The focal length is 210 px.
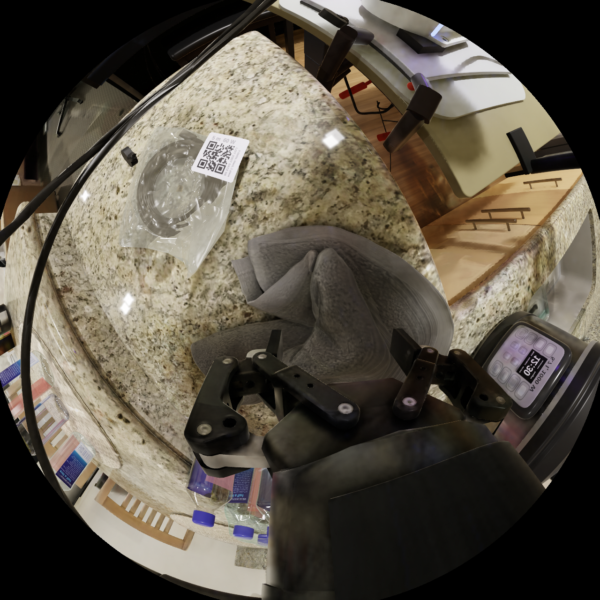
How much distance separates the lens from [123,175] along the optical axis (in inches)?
7.92

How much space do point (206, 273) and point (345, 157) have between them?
0.709 ft

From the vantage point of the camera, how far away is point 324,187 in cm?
21.5

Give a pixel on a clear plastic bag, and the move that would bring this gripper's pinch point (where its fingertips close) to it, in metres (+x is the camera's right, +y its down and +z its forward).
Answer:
(182, 195), offset (-0.166, -0.149, 0.032)

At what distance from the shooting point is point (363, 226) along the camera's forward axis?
0.742 ft

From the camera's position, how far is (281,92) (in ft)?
0.581

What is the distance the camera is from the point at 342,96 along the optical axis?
31.0cm

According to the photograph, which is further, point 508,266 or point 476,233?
point 476,233

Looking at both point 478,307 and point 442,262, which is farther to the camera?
point 442,262

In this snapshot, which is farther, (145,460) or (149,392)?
(149,392)

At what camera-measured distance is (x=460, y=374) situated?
0.104 m

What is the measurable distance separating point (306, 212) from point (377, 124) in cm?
116.5

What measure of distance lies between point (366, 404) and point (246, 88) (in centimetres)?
34.4

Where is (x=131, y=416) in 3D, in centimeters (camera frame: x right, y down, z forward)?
(-24.3, 16.7, 20.8)

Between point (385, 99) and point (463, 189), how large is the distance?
4.020 feet

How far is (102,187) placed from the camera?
203 mm

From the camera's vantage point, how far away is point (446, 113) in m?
0.167

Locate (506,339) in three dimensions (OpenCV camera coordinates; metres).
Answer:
(0.303, 0.057, 0.205)
